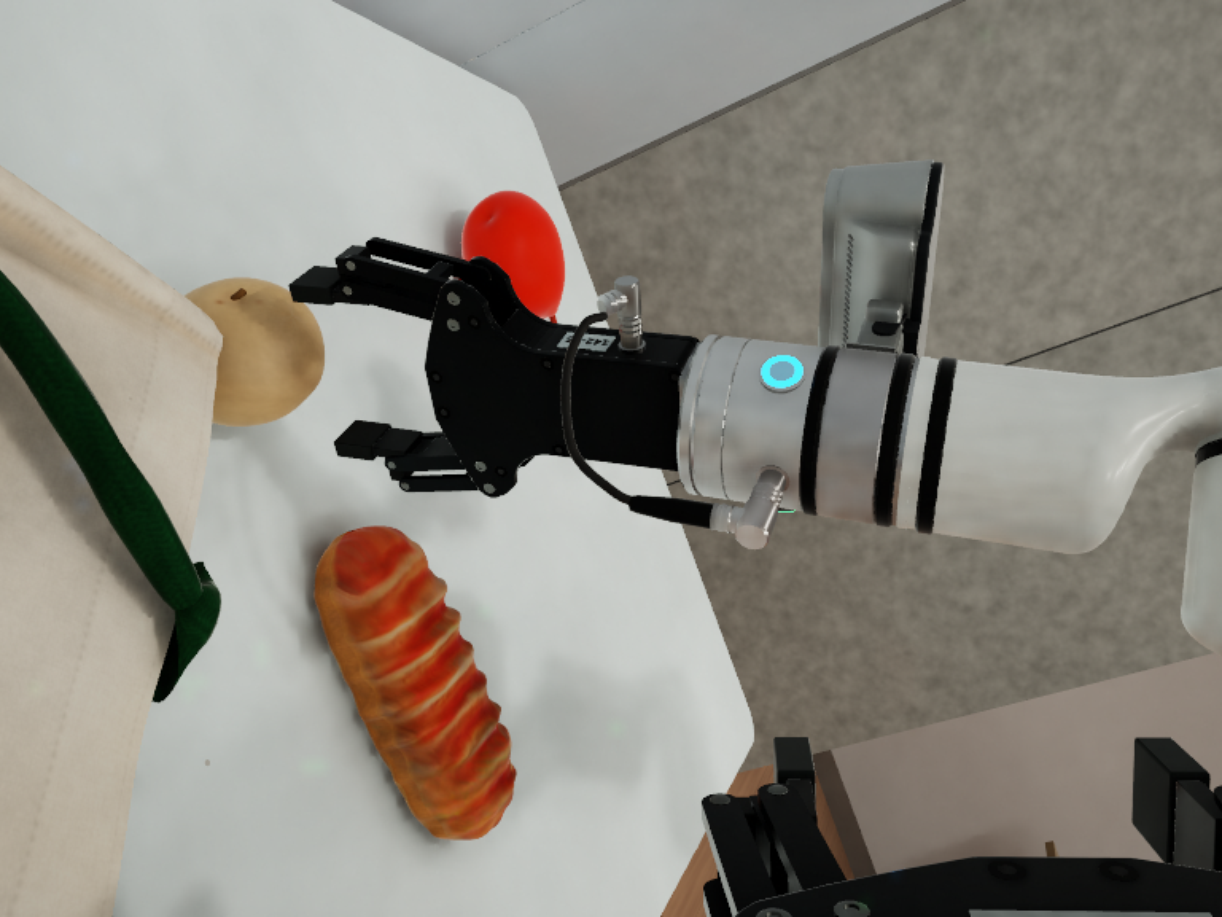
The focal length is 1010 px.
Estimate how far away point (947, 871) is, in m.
0.14
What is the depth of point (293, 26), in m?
0.57
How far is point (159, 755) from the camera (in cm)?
33.6
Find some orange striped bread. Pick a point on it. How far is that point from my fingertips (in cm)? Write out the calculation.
Where the fingertips would meet: pixel (968, 779), depth ≈ 19.5 cm
Orange striped bread: pixel (392, 651), depth ≈ 42.2 cm
Ahead = object depth - fingertip depth = 42.2 - 19.5 = 22.7 cm
Right of the fingertips ≈ -17.4 cm
Down from the fingertips ≈ 1.9 cm
Distance = √(ahead² + right² + down²) = √(22.7² + (-17.4)² + 1.9²) = 28.7 cm
